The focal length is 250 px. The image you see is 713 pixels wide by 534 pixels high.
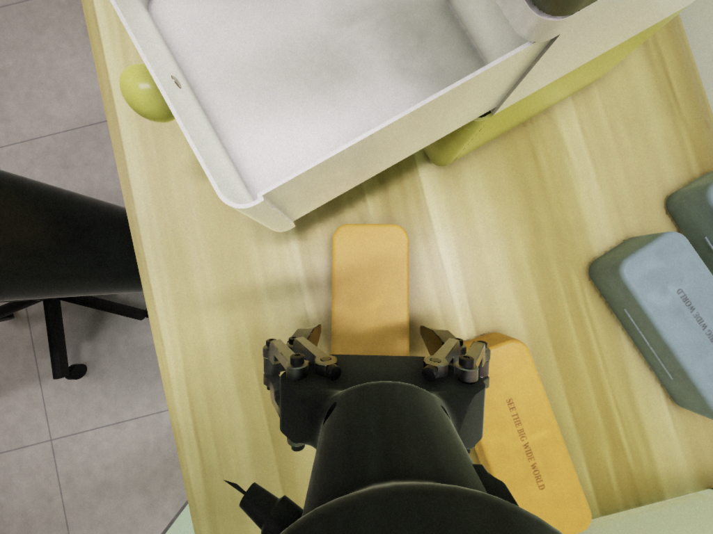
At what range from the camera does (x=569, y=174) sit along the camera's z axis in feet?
0.817

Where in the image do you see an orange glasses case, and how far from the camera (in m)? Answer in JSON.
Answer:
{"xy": [381, 326], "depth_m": 0.210}

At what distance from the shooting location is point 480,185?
0.817 ft

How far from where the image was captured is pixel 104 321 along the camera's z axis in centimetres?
98.2

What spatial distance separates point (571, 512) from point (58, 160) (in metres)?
1.737

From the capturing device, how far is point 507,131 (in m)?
0.251

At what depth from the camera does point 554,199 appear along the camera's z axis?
0.248 metres

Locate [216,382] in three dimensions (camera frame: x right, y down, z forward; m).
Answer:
(-0.136, 0.113, 0.241)

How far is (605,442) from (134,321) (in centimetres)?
134.6

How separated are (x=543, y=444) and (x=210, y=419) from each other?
0.976 ft

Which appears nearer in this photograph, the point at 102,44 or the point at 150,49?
the point at 150,49

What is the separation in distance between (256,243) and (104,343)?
1.203 meters

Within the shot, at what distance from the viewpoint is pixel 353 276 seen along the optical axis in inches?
8.34

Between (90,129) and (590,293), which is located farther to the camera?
(90,129)

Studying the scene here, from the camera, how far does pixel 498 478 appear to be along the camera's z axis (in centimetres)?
20.4

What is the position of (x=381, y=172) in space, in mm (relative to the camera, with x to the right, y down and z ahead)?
(26, -95, 250)

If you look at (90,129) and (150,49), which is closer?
(150,49)

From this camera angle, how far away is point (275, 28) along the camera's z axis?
0.180 m
